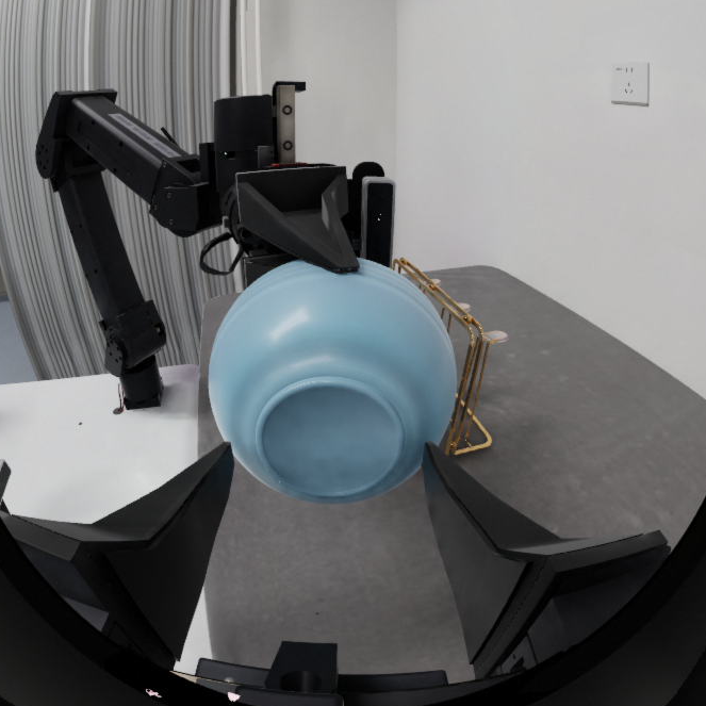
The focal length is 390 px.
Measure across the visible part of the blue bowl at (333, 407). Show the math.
Real size ≈ 10.1 cm
Edges: (208, 381), (456, 381)
Apparent size = 456 - 208 = 248 px
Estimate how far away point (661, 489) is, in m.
0.329
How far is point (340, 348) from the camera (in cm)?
13.0
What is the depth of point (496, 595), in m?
0.064
